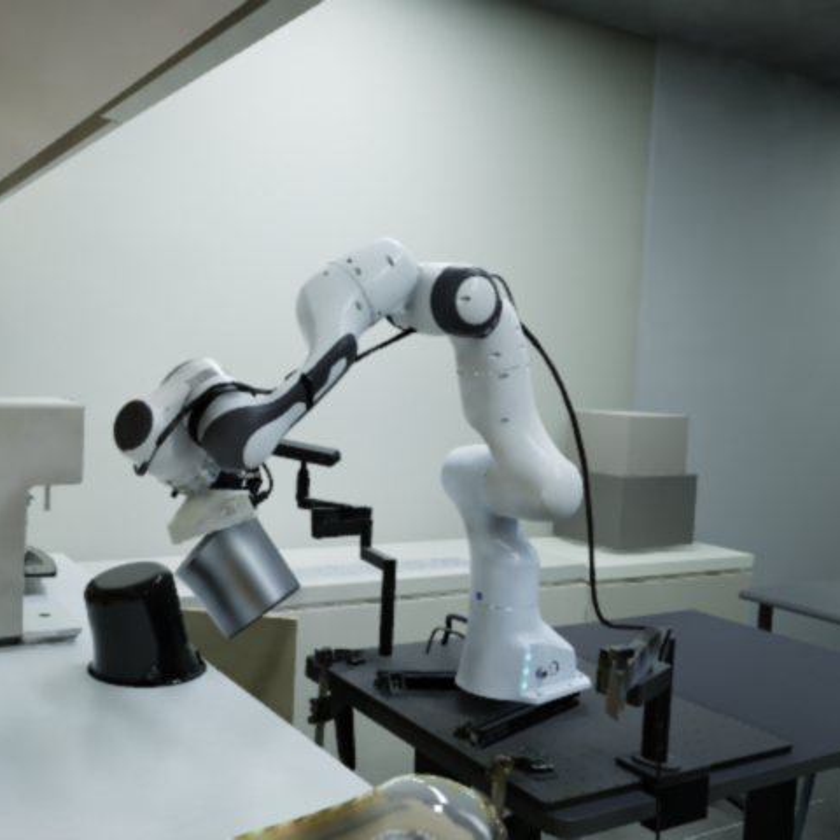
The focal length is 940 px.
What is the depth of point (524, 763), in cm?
127.5
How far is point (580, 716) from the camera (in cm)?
151.3
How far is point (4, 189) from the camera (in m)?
1.279
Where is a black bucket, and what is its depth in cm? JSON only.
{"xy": [154, 620], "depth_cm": 133.0}
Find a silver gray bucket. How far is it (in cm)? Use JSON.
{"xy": [226, 588], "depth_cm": 145.0}
